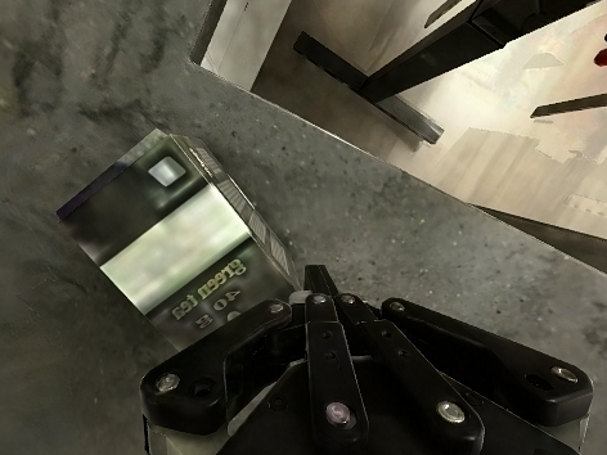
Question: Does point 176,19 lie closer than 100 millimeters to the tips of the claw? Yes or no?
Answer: No.

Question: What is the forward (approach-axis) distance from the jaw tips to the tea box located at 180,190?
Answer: Around 14 millimeters.

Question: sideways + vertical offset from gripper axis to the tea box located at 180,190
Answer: Left by 77 millimeters, then up by 50 millimeters.

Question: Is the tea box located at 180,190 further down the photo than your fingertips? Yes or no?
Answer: No.

